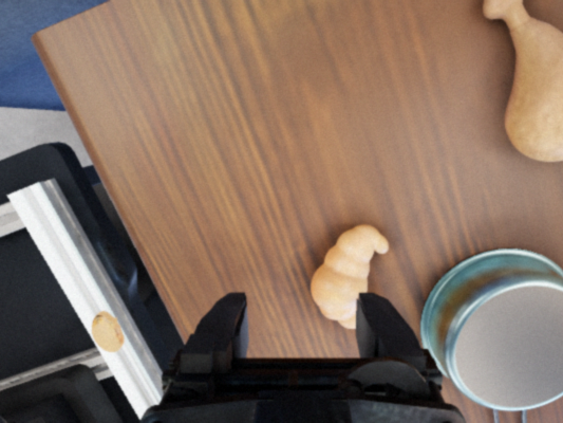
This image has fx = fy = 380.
The croissant near x=343, y=292 is at a depth of 20.9 centimeters.
Looking at pixel x=88, y=159 and pixel x=129, y=120, the camera sits closer to pixel x=129, y=120.
From pixel x=551, y=323 to the croissant near x=343, y=292 it is 11.7 centimeters.
Along the depth axis, the silver metal pot near x=537, y=317 lies beyond pixel x=550, y=72 by 3.0 centimeters.
